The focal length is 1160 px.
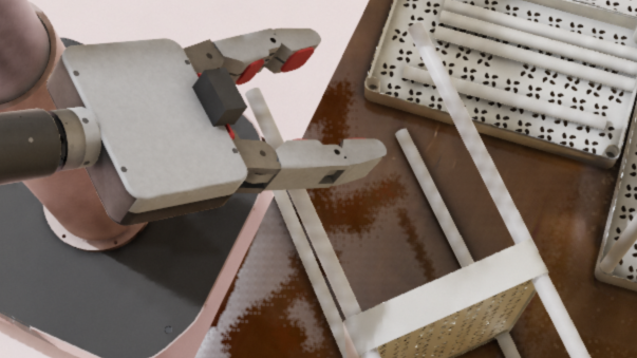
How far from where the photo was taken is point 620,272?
139.1 centimetres

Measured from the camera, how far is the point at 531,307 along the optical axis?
4.550 ft

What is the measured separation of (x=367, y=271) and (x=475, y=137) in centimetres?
34.3

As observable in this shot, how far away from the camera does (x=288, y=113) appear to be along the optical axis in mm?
2281

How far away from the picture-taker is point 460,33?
4.864 ft

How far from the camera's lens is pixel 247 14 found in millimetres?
2353

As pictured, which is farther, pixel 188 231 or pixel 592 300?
pixel 188 231

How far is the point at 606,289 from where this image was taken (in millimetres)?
1390

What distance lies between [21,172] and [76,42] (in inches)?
50.86

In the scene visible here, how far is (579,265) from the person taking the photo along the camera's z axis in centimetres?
140.1

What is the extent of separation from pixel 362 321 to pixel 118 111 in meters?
0.315

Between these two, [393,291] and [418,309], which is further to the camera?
[393,291]

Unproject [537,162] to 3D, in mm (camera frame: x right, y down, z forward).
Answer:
(271, -21, 1444)

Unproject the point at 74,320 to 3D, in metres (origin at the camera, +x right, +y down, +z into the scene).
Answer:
(-0.403, 0.234, 1.921)

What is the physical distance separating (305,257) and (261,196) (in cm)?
61.0

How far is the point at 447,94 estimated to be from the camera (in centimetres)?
113.2

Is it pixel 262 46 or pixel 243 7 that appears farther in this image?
pixel 243 7
